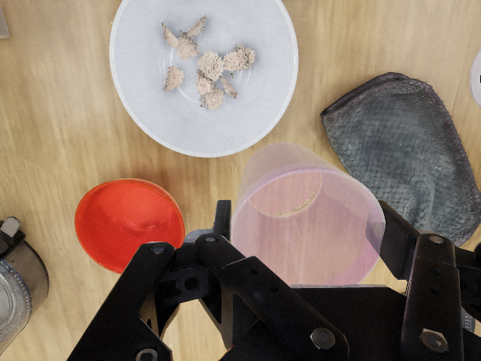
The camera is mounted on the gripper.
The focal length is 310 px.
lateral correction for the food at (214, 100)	left
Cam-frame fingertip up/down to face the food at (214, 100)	up
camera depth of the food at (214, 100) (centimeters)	31.1
